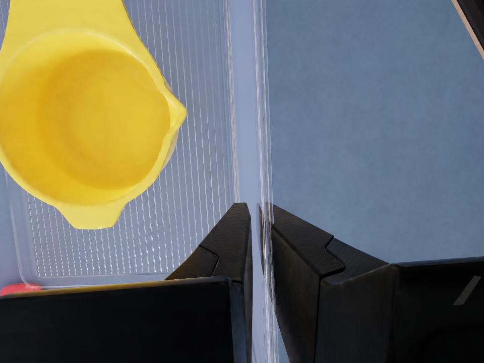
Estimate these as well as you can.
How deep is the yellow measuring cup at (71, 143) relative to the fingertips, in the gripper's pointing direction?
7.8 cm
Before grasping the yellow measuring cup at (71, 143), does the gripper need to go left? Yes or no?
Yes
